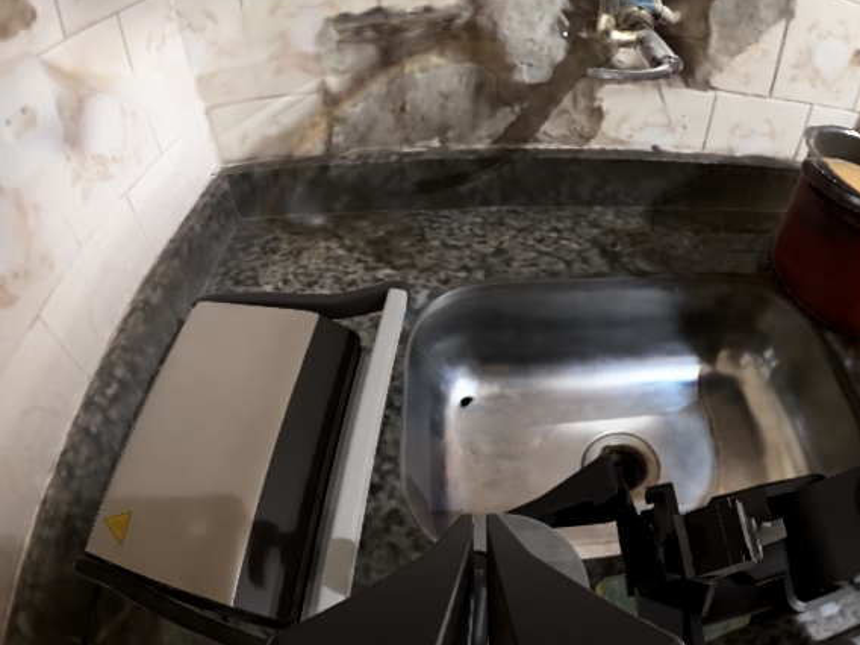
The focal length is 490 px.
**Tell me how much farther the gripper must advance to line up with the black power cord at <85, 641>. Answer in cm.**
5.8 centimeters

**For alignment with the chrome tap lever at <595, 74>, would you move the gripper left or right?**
right

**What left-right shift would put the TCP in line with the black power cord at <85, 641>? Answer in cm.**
29.3 centimeters left

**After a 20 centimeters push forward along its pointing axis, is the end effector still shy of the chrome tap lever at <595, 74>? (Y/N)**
Y

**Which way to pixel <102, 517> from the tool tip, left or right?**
left

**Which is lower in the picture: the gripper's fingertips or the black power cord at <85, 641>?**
the black power cord at <85, 641>

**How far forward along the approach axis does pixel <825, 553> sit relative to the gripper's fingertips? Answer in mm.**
51 millimeters

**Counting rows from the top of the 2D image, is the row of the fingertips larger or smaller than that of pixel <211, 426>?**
larger

